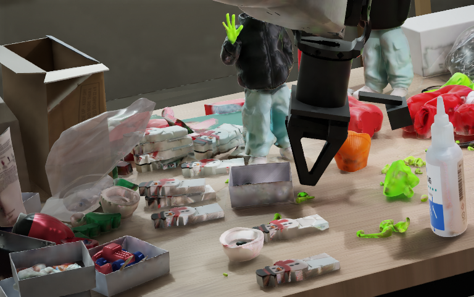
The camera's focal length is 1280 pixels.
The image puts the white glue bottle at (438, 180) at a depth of one hundred twenty-eight centimetres.
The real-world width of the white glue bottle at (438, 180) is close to four centimetres.
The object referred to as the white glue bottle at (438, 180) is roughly eleven centimetres long.
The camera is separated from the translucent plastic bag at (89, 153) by one hundred forty-five centimetres.
